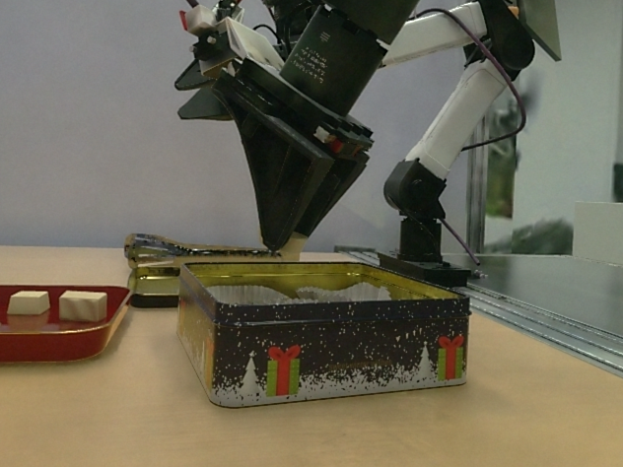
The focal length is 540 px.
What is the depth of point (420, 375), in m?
0.331
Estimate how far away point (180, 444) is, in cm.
24.7
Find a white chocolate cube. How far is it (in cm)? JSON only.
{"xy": [37, 299], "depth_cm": 45.5}
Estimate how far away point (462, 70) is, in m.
1.190
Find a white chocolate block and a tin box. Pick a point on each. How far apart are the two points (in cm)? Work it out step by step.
White chocolate block: at (86, 308), depth ≈ 43.9 cm
Tin box: at (249, 374), depth ≈ 29.2 cm
Offset in the image plane ≈ 15.0 cm
Depth offset = 43.9 - 29.2 = 14.7 cm
Distance = √(offset in the image plane² + depth offset²) = √(15.0² + 14.7²) = 21.0 cm
